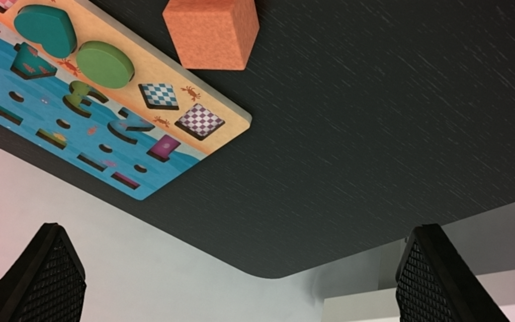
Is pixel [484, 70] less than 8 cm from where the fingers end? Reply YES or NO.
NO

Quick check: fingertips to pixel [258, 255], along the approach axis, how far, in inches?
9.2 in

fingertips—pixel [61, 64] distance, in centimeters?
25.8 cm

